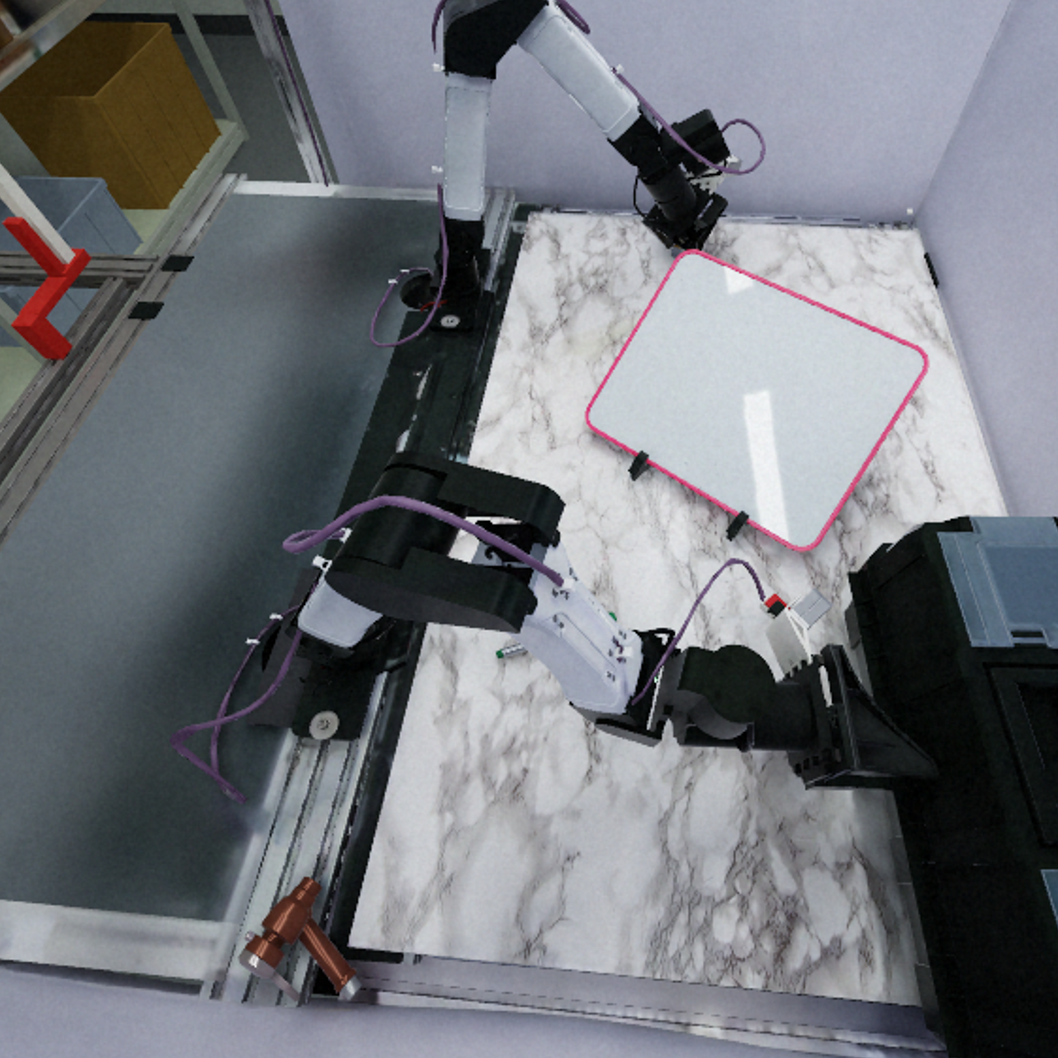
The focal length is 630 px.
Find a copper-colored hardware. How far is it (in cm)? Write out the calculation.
Pixel: (281, 925)
Opposite edges: (268, 912), (352, 996)
Apparent size = sqrt((352 - 268)**2 + (996 - 912)**2) = 119 px
Actual size ~ 10.2 cm
Depth = focal length * actual size / apparent size = 630 * 10.2 / 119 = 54.0 cm
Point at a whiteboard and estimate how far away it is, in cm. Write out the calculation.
Pixel: (715, 355)
Opposite edges: (639, 319), (873, 458)
Apparent size = sqrt((873 - 639)**2 + (458 - 319)**2) = 272 px
Actual size ~ 35.0 cm
Depth = focal length * actual size / apparent size = 630 * 35.0 / 272 = 81.1 cm
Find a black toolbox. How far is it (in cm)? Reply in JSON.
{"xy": [1028, 915], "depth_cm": 41.4}
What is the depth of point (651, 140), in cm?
85.0
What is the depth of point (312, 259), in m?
1.106
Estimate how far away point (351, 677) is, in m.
0.686
